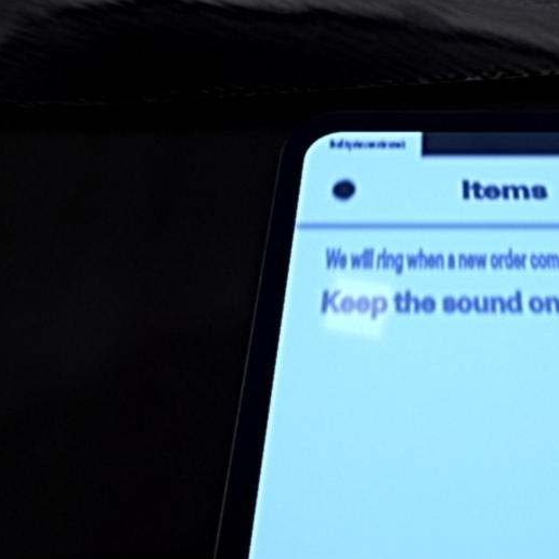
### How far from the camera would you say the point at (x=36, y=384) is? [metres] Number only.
0.110

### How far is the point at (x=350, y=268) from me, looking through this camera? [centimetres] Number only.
7.6

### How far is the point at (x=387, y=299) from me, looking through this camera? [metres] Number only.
0.071

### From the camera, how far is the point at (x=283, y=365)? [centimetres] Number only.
7.1

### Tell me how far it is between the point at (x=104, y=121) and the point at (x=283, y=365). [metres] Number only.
0.093

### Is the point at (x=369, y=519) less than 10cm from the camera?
yes

